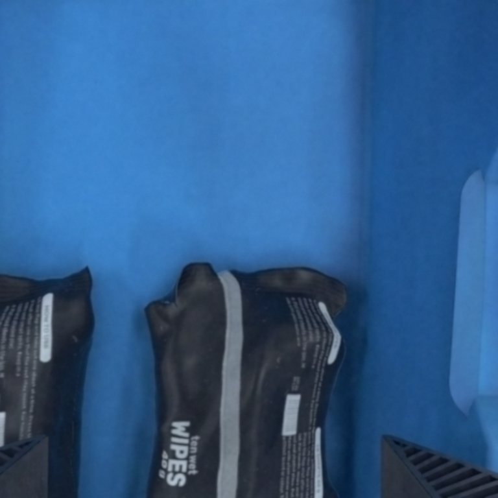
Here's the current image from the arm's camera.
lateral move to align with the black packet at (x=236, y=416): 0.5 centimetres to the right.
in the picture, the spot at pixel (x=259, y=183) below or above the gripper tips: Above.
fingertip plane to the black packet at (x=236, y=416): 2.9 centimetres.
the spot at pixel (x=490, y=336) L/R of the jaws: Right.
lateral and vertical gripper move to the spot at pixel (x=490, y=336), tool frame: 8.5 centimetres to the right, 3.5 centimetres up.
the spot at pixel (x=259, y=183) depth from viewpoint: 21.5 centimetres.
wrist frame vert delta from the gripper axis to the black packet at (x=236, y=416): 0.3 centimetres up.
